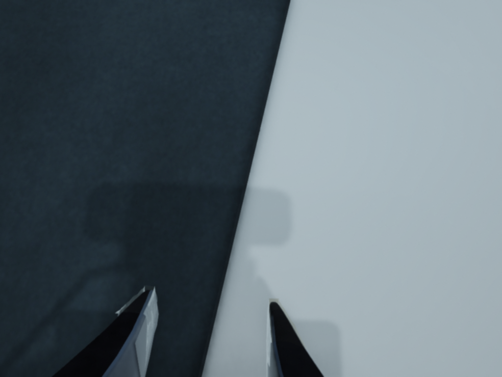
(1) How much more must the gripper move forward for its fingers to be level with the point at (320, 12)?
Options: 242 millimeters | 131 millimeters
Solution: 131 millimeters
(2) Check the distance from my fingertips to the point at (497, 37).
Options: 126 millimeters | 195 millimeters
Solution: 195 millimeters
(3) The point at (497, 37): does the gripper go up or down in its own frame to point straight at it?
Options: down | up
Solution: up
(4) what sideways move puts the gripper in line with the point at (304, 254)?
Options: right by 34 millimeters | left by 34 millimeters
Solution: right by 34 millimeters
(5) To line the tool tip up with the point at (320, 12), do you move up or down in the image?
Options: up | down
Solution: up
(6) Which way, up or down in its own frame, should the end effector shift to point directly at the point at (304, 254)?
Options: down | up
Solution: down
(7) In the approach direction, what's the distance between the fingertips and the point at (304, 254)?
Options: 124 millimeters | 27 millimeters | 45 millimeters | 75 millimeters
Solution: 45 millimeters
